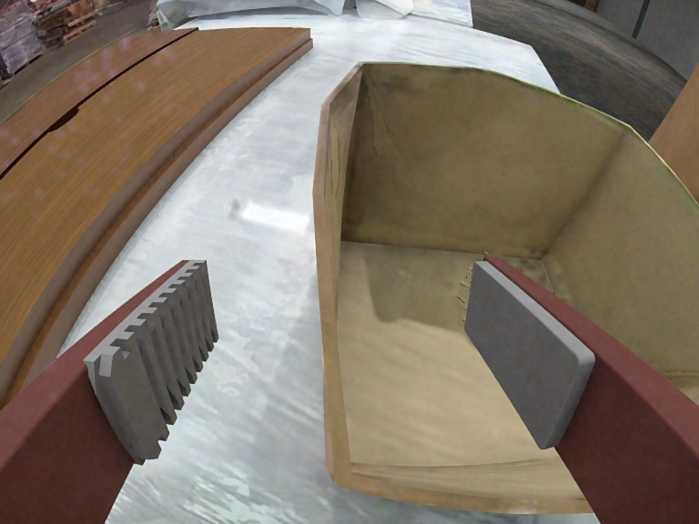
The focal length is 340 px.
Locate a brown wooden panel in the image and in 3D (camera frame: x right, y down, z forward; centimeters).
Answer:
(99,166), at (-30.4, -11.7, 32.8)

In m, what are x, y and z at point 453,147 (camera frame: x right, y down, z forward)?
(0.078, -0.085, 0.238)

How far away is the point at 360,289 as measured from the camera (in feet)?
0.95

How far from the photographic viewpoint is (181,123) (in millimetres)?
374

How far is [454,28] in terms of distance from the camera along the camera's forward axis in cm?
84.9

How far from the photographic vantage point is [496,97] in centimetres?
20.7

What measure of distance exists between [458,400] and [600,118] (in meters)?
0.24

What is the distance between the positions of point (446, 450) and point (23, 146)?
74.7cm

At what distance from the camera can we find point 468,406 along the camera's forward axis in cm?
23.1

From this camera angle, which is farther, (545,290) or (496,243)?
(496,243)

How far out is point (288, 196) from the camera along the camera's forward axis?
0.36m

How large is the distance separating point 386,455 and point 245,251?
22.0 centimetres

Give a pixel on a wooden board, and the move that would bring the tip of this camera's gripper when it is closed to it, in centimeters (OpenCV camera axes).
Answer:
(101, 265), offset (-25.3, -0.5, 21.1)

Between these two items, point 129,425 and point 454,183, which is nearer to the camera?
point 129,425

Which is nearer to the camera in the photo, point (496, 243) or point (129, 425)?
point (129, 425)

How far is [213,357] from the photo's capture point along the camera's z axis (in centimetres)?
25.4

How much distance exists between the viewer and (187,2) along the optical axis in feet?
2.85

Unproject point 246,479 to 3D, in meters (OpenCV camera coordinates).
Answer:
(-0.073, 0.154, 0.200)

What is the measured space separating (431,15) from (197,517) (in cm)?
133.3
